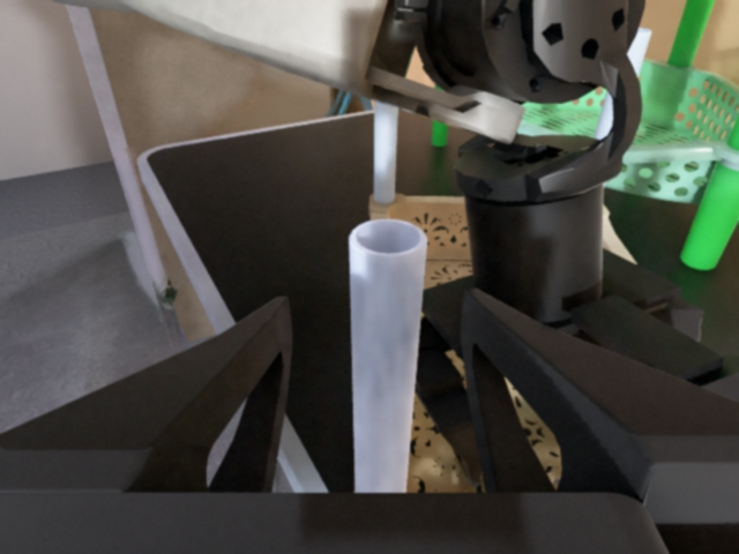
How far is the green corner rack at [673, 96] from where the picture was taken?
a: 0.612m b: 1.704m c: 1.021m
a
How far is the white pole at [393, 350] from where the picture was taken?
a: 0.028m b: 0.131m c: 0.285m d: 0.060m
b
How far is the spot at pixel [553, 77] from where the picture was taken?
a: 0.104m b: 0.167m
b
